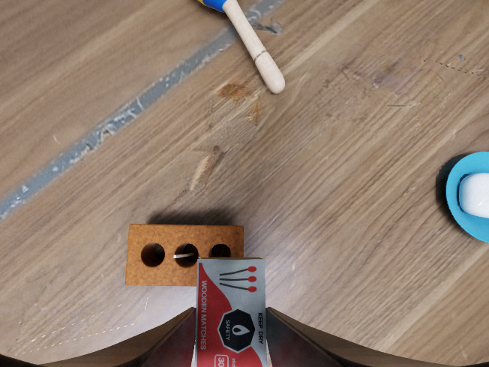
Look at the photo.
How far off is the brown block near column 181, row 274 from the hand's fingertips in mm?
Answer:
around 79 millimeters
